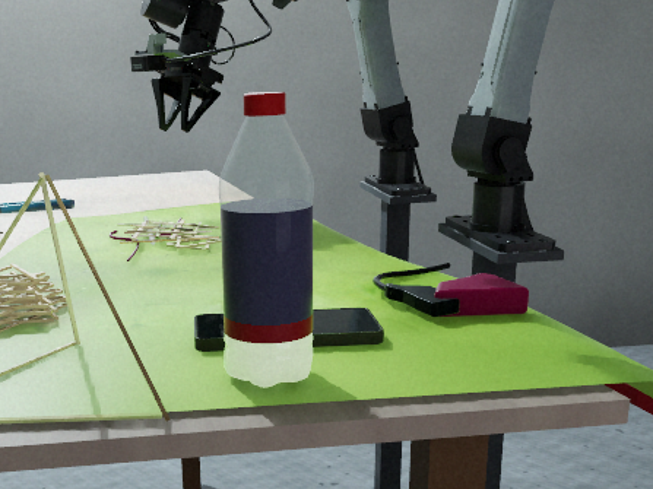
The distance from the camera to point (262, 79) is 2.71 m.
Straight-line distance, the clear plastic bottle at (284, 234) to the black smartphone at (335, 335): 0.15 m.
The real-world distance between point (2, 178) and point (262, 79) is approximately 0.88 m.
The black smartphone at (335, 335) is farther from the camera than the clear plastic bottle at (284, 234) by 0.12 m.
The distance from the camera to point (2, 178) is 2.59 m.
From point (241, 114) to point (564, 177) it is 1.09 m.
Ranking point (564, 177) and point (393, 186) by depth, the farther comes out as point (564, 177).
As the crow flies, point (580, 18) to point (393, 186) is 1.61 m.
